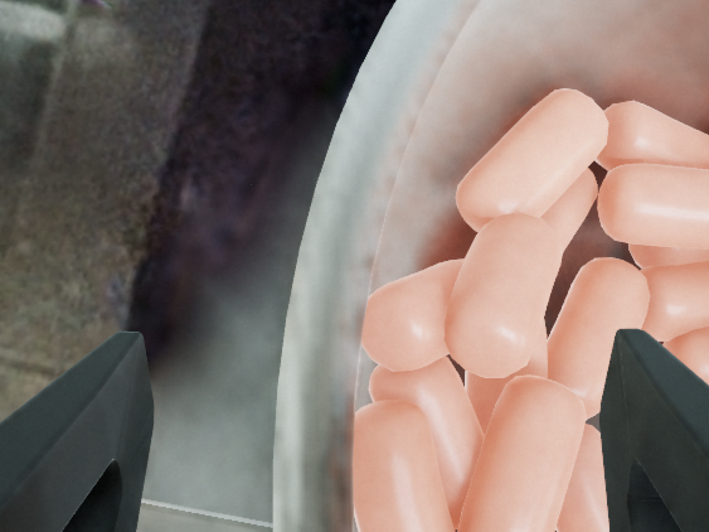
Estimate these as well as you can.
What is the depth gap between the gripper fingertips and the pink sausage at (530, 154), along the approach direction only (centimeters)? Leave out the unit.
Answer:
10.4
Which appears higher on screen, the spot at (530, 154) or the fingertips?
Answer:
The spot at (530, 154).
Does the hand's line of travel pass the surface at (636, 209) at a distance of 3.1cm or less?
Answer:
No.
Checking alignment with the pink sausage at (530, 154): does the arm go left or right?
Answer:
right
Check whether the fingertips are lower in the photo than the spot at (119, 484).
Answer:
No.
